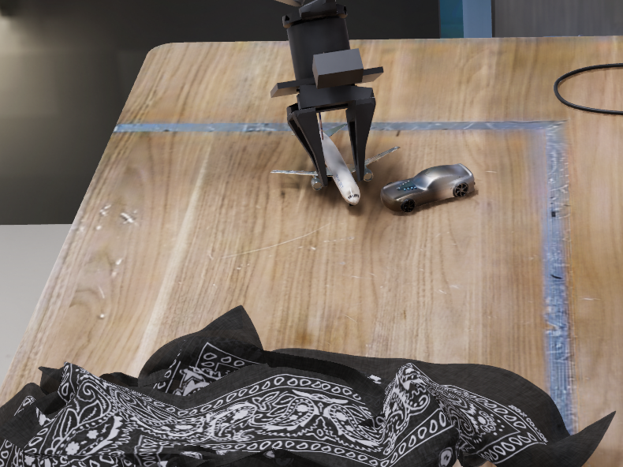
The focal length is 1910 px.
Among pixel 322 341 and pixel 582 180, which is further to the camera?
pixel 582 180

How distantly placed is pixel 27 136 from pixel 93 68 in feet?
0.646

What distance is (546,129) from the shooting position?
1.938 meters

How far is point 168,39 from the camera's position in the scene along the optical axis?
342.4 cm

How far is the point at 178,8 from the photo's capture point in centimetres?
339.1

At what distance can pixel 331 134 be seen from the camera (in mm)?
1916

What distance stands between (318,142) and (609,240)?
287mm

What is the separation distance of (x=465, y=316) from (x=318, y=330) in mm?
127

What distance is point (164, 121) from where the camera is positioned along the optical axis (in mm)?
2019

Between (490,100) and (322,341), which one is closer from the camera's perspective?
(322,341)

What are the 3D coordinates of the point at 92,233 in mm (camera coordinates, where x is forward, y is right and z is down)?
(1820, -208, 0)

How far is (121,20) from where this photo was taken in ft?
11.203

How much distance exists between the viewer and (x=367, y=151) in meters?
1.924

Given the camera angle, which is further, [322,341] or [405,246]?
[405,246]

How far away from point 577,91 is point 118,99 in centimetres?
161.8

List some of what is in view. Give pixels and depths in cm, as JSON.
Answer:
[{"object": "toy plane", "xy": [330, 149], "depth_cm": 188.1}]

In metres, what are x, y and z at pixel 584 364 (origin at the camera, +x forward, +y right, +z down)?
(1.570, 0.224, 0.107)

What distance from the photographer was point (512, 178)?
6.082 ft
